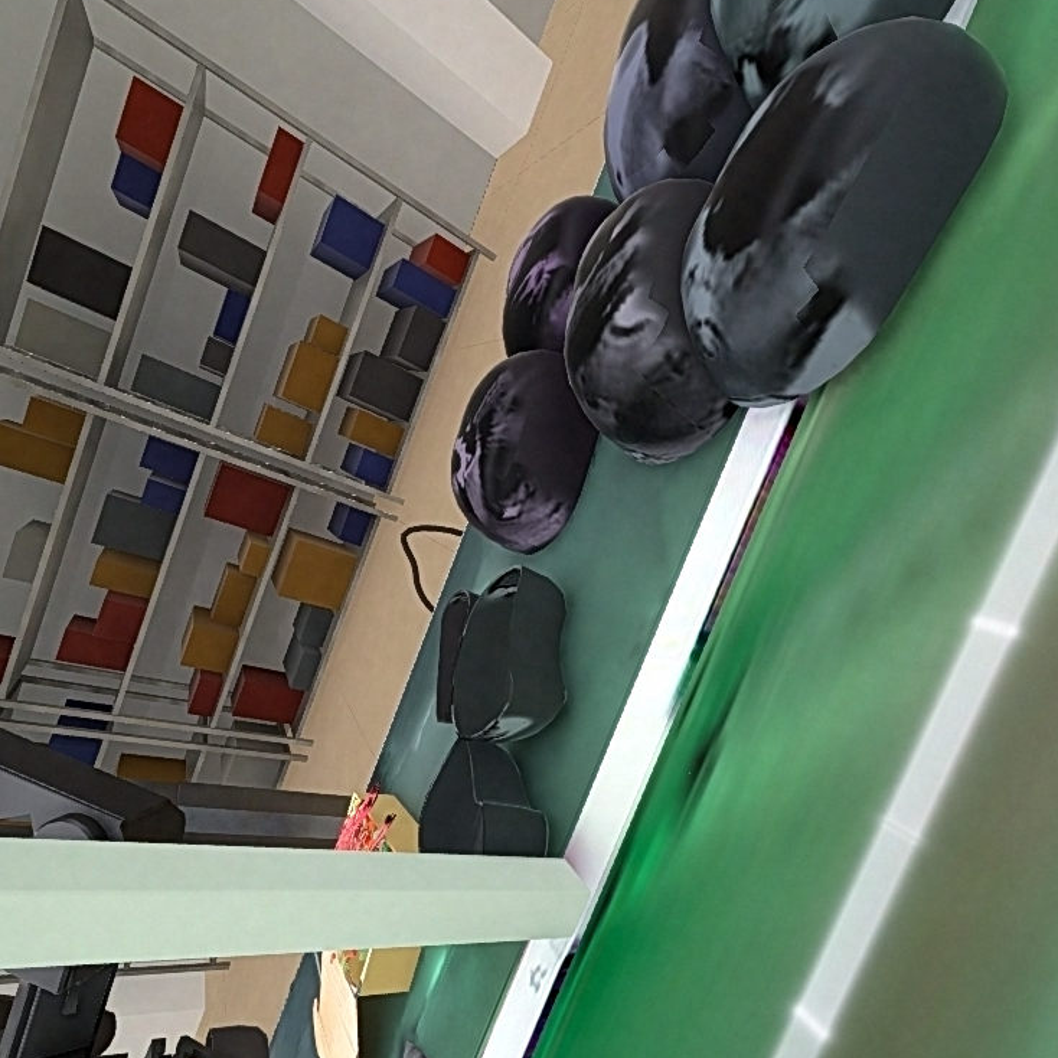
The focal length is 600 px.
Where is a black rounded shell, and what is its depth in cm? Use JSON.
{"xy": [843, 235], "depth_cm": 34.0}
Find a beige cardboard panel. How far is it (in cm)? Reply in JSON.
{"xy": [332, 1034], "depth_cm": 66.3}
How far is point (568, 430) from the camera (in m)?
0.57
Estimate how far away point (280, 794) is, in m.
1.10
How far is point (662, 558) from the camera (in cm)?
47.3
